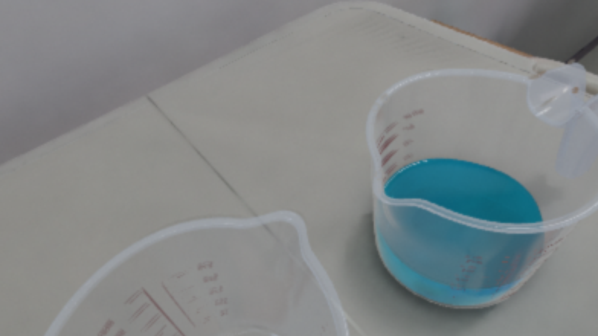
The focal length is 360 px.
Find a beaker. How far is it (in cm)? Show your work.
Location: (517, 142)
Edge pixels: (497, 70), (509, 297)
Apparent size = √((509 − 497)² + (297 − 70)²) = 227 px
True size ≈ 10.3 cm
Depth = focal length × true size / apparent size = 360 × 10.3 / 227 = 16.3 cm
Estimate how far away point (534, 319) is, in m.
0.175
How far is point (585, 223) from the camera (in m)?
0.205
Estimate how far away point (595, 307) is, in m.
0.176
